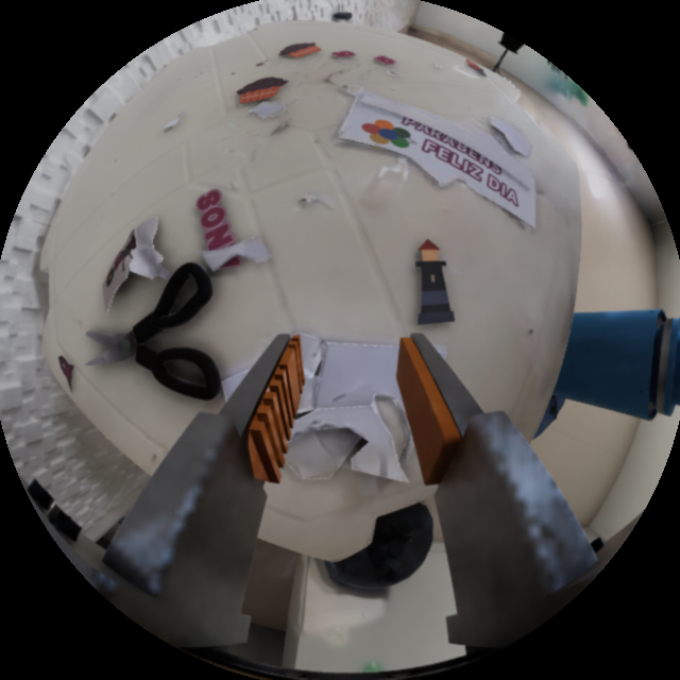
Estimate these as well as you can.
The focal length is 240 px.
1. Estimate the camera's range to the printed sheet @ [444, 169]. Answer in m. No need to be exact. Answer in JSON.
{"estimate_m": 0.13}
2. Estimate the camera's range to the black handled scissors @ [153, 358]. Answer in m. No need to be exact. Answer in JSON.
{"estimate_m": 0.12}
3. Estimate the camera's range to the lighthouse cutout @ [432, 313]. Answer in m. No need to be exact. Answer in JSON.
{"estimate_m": 0.13}
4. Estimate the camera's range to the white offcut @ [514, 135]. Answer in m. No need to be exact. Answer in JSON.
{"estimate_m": 0.13}
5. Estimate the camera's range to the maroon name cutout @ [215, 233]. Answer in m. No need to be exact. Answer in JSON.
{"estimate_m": 0.13}
